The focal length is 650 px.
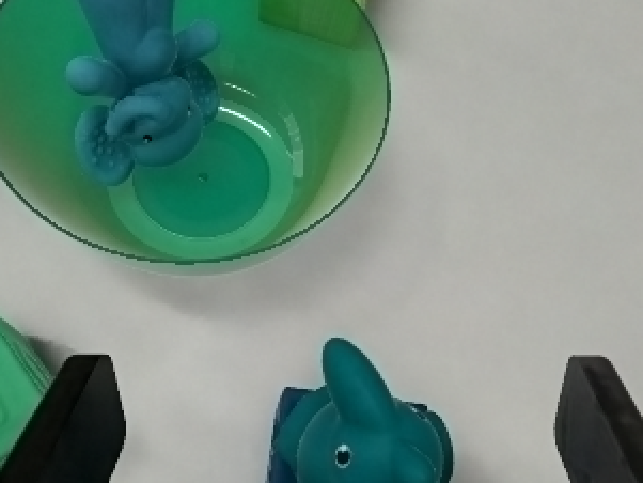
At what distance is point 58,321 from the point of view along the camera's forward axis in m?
0.288

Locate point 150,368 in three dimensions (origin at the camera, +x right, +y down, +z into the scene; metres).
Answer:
(-0.074, 0.056, 0.285)

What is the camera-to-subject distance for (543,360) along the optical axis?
1.008 ft

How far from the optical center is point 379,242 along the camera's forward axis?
32.1 cm

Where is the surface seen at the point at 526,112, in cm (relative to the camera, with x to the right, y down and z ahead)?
(11.5, -7.2, 36.2)

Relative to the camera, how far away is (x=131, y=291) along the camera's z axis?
297 mm

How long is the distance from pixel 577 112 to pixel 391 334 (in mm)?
174

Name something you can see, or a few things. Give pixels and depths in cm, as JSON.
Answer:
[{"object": "teal toy bird", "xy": [347, 460], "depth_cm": 17.5}]

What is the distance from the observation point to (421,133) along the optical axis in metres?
0.348

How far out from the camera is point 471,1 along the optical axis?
0.388 m

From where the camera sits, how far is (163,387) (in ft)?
0.926

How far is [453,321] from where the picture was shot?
1.015 ft

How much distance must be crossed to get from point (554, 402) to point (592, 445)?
20.8cm
